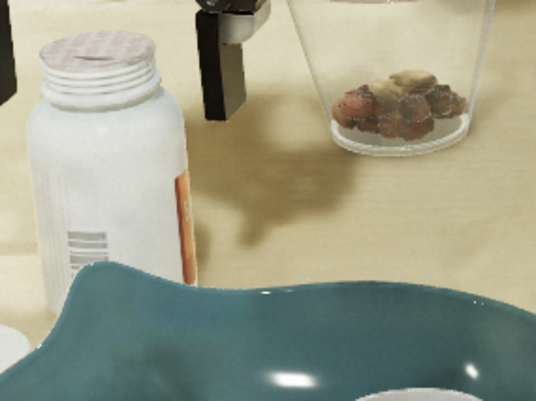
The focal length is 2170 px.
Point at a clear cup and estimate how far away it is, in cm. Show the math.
Position in the image: (416, 29)
Edge pixels: (291, 18), (483, 61)
Span in pixels = √((483 - 291)² + (61 - 18)²) = 197 px
Physical span ≈ 7.5 cm
Distance = focal length × physical span / span in pixels = 2170 × 7.5 / 197 = 82.6 cm
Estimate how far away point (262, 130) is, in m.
0.86
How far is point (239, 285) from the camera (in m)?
0.73
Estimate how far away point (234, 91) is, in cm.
69.8
